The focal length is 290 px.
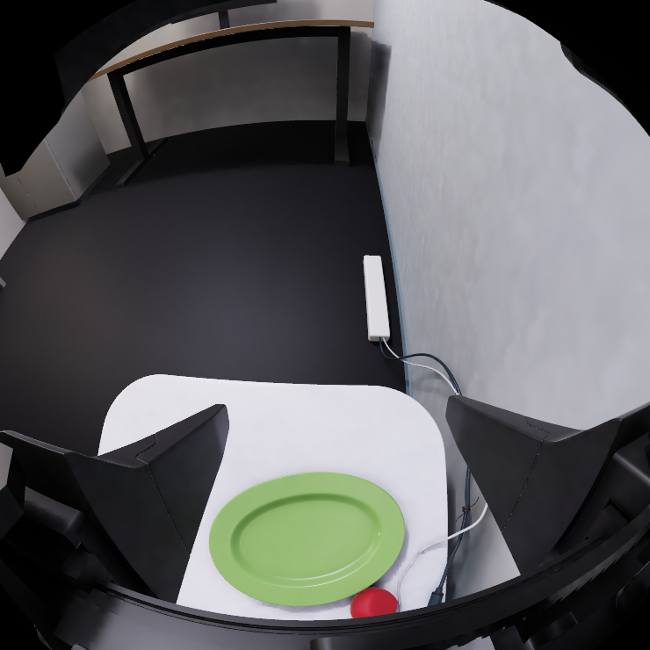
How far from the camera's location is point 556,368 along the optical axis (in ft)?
0.675

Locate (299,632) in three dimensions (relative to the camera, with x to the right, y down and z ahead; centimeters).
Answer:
(-0.4, 4.9, 2.7)

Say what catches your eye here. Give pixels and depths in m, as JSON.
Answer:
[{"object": "green plate", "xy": [292, 539], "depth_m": 0.275}]

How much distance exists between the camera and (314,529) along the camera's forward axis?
0.283 metres

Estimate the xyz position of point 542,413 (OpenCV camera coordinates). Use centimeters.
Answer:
(21.0, 8.5, 21.8)

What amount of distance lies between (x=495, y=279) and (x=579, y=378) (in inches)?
7.11

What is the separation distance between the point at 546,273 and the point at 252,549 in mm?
436

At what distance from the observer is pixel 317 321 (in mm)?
827

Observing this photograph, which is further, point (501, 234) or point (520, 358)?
point (501, 234)

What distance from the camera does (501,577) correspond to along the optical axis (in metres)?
0.198

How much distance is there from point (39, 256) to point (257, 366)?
5.103 feet

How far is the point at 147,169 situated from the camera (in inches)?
55.55

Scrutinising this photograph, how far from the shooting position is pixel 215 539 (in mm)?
259

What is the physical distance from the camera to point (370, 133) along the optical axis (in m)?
1.477

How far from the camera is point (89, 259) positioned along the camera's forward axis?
0.997 metres

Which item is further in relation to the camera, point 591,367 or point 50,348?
point 50,348

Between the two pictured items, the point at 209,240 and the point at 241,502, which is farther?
the point at 209,240

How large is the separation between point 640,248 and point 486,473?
0.626ft
